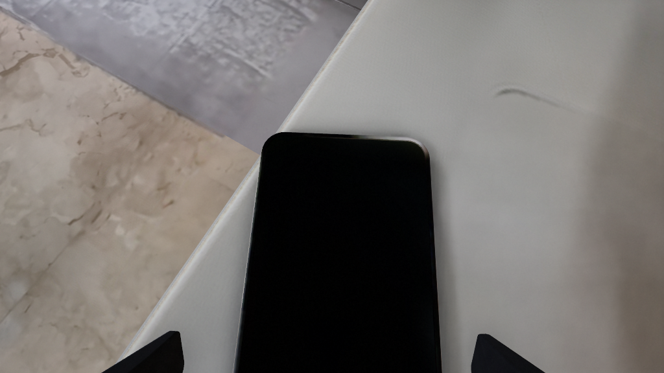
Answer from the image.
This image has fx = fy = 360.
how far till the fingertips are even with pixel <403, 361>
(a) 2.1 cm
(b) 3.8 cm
(a)
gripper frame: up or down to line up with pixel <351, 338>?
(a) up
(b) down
(b)
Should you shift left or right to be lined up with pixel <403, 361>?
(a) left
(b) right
(b)
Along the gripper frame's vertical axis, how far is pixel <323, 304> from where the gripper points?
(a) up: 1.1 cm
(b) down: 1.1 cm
(b)
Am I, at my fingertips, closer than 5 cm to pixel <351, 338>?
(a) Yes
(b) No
(a)
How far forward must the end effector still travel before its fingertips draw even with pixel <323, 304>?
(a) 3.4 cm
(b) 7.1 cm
(a)
